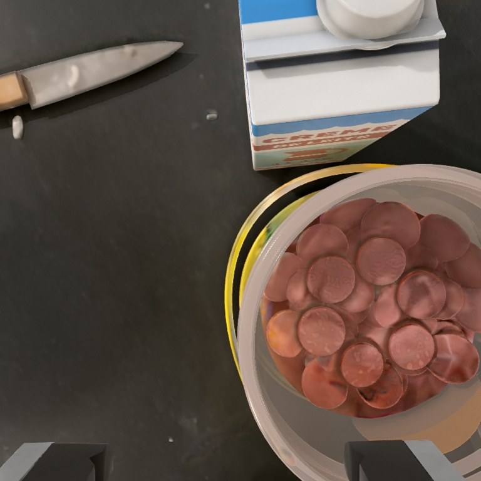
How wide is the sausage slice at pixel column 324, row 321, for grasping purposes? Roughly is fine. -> About 3 cm.
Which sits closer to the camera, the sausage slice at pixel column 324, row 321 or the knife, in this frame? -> The sausage slice.
